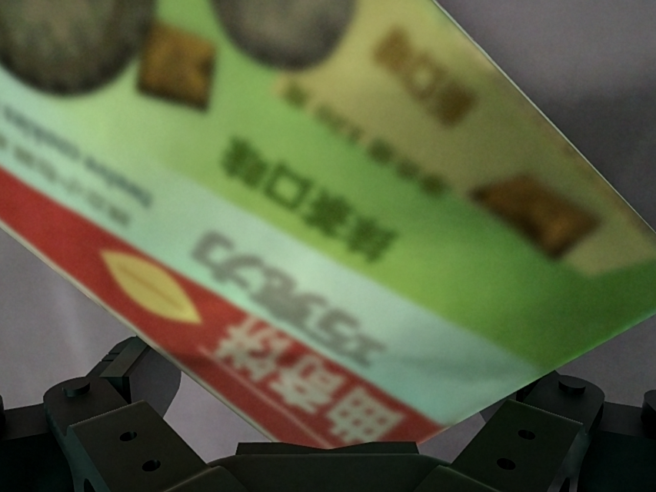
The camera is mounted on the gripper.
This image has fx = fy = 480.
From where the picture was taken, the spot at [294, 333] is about 10.7 cm away.
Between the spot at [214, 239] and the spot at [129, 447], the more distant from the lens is the spot at [214, 239].
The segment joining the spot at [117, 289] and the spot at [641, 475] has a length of 11.6 cm.
